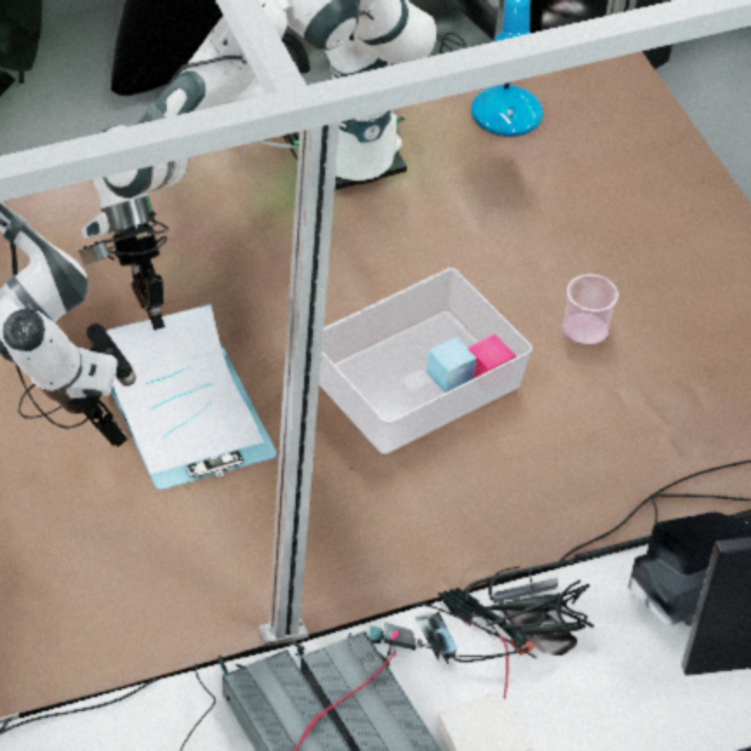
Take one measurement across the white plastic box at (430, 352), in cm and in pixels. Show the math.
Physical size ≈ 34.0 cm
Endpoints: (334, 401), (503, 316)
Size in pixels = √((503 - 334)² + (401 - 316)²) = 189 px
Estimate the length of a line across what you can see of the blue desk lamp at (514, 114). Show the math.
Physical size ≈ 13.9 cm
Endpoints: (476, 95), (538, 126)
Size in pixels = √((538 - 476)² + (126 - 95)²) = 69 px
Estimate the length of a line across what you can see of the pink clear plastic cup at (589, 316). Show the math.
Physical size ≈ 12.8 cm
Endpoints: (586, 345), (594, 274)
Size in pixels = √((594 - 586)² + (345 - 274)²) = 71 px
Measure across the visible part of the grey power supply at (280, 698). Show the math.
Physical size ≈ 12.5 cm
Endpoints: (240, 723), (307, 683)
Size in pixels = √((307 - 240)² + (723 - 683)²) = 78 px
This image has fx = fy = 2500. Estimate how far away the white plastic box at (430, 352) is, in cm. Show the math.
Distance = focal length × physical size / size in pixels = 2500 × 34.0 / 189 = 449.7 cm
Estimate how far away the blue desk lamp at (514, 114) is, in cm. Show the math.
Distance = focal length × physical size / size in pixels = 2500 × 13.9 / 69 = 503.6 cm
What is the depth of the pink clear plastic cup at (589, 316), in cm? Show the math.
Distance = focal length × physical size / size in pixels = 2500 × 12.8 / 71 = 450.7 cm
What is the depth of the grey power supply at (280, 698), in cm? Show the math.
Distance = focal length × physical size / size in pixels = 2500 × 12.5 / 78 = 400.6 cm
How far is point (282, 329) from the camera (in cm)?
455.1
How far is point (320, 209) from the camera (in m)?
3.37
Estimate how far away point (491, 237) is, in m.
4.69
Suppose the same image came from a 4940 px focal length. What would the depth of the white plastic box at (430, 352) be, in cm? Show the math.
Distance = focal length × physical size / size in pixels = 4940 × 34.0 / 189 = 888.7 cm
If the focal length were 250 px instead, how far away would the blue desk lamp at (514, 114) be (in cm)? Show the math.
Distance = focal length × physical size / size in pixels = 250 × 13.9 / 69 = 50.4 cm
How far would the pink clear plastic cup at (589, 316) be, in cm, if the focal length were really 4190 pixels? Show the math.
Distance = focal length × physical size / size in pixels = 4190 × 12.8 / 71 = 755.4 cm
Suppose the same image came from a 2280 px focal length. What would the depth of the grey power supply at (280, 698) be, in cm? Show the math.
Distance = focal length × physical size / size in pixels = 2280 × 12.5 / 78 = 365.4 cm
